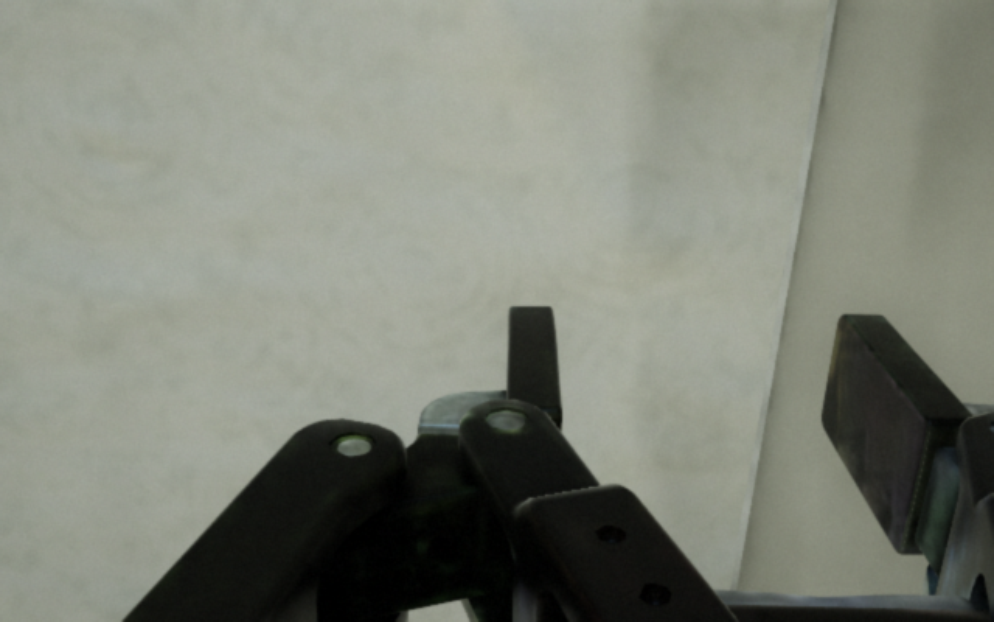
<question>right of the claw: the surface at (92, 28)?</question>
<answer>nope</answer>
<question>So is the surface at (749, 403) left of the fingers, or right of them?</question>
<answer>Right!</answer>
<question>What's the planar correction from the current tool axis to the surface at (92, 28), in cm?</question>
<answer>You'd move 10.8 centimeters left and 5.0 centimeters up.</answer>
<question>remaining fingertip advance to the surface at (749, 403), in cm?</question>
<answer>3.7 centimeters from the fingertips.</answer>
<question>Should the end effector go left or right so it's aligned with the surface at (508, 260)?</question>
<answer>I'd say left.</answer>
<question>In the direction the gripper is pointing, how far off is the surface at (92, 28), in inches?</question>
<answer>Approx. 1.5 inches.</answer>
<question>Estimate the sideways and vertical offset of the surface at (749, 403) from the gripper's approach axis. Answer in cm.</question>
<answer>It's 2.2 centimeters right and 2.9 centimeters down.</answer>
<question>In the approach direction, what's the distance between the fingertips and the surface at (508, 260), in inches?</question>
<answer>Still 1.5 inches.</answer>
